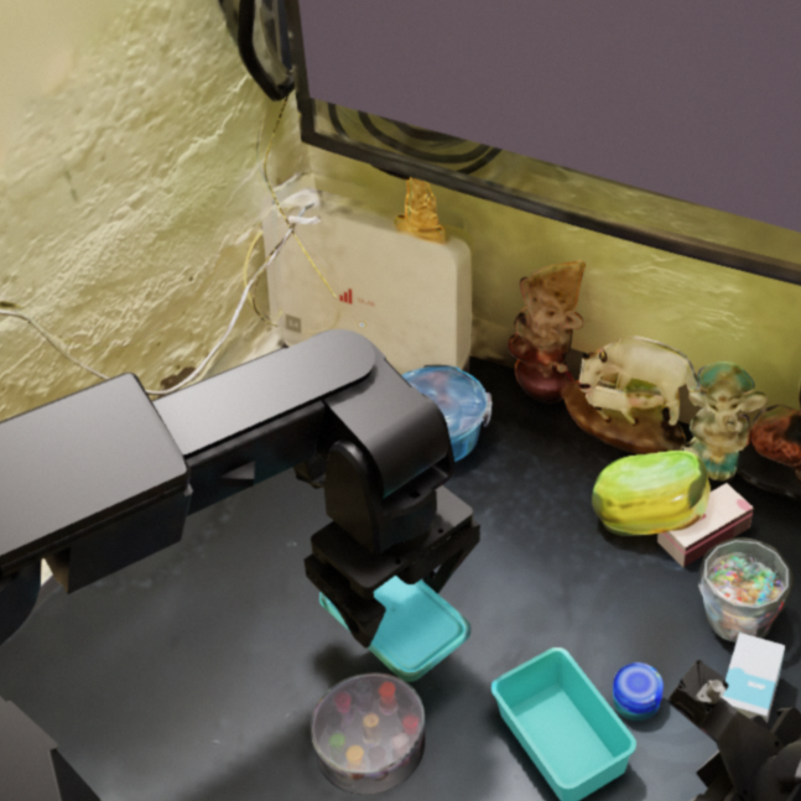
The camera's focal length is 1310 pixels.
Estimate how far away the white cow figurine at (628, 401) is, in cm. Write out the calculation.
Physical size ≈ 10.9 cm
Edges: (616, 446), (647, 338)
Size in pixels = √((647 − 616)² + (446 − 338)²) = 112 px
Distance = focal length × physical size / size in pixels = 1310 × 10.9 / 112 = 127.5 cm
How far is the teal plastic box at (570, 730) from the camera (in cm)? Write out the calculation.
Physical size ≈ 10.8 cm
Edges: (523, 663), (607, 783)
Size in pixels = √((607 − 523)² + (783 − 663)²) = 146 px
Distance = focal length × physical size / size in pixels = 1310 × 10.8 / 146 = 96.9 cm
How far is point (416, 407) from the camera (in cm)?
87.9
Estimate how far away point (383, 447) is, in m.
0.855
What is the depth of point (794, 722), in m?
0.839
